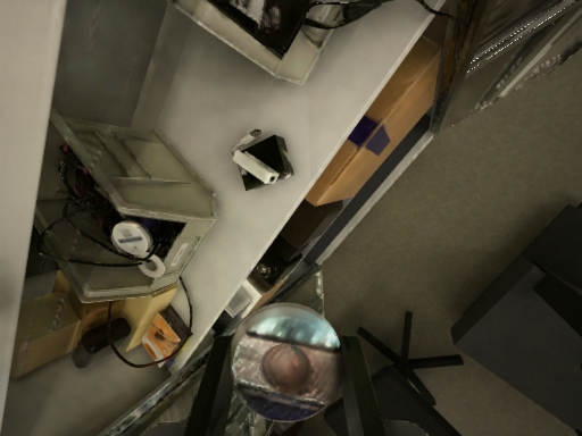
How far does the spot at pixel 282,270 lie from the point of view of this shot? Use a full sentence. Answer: In this image, the depth of the spot at pixel 282,270 is roughly 76.4 cm.
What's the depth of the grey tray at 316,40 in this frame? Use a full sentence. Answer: From the lens, the grey tray at 316,40 is about 28.6 cm away.
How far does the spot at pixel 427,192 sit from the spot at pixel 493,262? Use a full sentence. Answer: The distance separating the spot at pixel 493,262 and the spot at pixel 427,192 is roughly 43.1 cm.
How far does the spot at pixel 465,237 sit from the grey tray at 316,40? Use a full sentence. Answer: The actual distance between the grey tray at 316,40 and the spot at pixel 465,237 is close to 123.2 cm.
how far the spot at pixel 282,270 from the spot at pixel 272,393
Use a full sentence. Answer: The real-world distance between the spot at pixel 282,270 and the spot at pixel 272,393 is approximately 68.2 cm.
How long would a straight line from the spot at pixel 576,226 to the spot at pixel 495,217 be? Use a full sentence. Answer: Taking depth into account, the spot at pixel 576,226 and the spot at pixel 495,217 are 24.3 cm apart.
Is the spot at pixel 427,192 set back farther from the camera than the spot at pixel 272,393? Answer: yep
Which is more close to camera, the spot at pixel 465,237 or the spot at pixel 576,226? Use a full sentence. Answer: Looking at the spot at pixel 465,237 and the spot at pixel 576,226, what sits nearer the lens is the spot at pixel 576,226.
